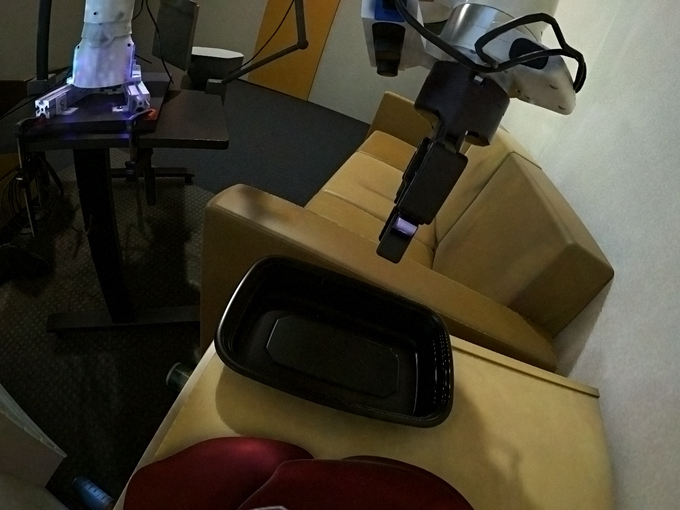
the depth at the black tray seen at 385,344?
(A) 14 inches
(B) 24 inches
A
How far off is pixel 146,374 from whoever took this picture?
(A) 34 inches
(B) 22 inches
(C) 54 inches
A
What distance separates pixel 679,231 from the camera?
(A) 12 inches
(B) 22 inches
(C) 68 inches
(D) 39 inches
A
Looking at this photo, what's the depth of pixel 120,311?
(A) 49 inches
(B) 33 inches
B
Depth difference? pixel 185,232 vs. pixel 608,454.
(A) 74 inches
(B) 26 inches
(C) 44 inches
C
